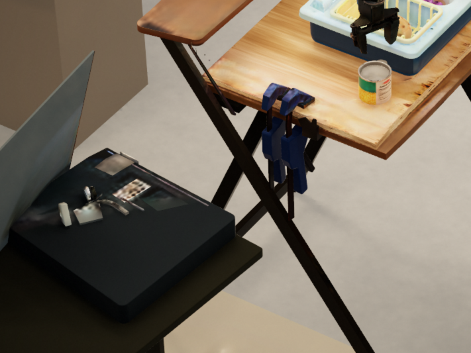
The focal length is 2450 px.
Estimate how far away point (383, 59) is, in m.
4.573
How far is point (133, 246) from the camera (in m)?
4.285
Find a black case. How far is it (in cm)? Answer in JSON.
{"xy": [143, 240], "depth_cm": 429.6}
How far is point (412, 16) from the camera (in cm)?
464.7
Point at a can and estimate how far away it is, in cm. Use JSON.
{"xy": [377, 96], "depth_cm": 449.8}
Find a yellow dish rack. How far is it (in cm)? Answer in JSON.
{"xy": [440, 10], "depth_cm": 458.8}
